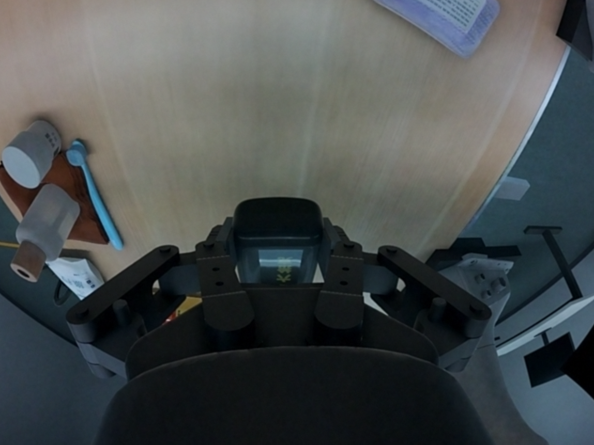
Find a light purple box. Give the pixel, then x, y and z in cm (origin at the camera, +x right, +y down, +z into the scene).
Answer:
(435, 12), at (9.2, -13.6, 13.1)

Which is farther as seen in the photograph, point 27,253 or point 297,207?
point 27,253

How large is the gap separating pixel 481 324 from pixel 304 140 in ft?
0.67

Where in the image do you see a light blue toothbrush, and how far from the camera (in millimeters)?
(73, 155), 206 millimeters

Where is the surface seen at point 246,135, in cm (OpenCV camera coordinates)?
(-4.4, -7.5, 23.0)

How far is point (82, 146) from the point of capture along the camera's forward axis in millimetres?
212

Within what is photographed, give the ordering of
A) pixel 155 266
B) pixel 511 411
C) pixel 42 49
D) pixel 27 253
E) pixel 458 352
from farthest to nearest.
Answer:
pixel 511 411 → pixel 27 253 → pixel 42 49 → pixel 155 266 → pixel 458 352

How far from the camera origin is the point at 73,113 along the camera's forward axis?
7.42 inches

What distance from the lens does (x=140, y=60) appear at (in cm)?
16.6

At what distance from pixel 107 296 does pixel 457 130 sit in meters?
0.29

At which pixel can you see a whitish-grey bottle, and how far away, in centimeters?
[56, 224], 22.9 centimeters

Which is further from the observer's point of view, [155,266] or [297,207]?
[297,207]

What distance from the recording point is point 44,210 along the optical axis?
22.0cm

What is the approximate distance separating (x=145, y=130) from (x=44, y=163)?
0.11m

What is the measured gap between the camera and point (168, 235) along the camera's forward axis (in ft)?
1.09

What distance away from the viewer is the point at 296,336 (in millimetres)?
68

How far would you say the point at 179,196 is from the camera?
11.08 inches

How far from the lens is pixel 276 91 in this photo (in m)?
0.20

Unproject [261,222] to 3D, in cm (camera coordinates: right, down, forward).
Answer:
(-1.7, 0.0, 13.5)

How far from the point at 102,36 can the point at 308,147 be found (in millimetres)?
203
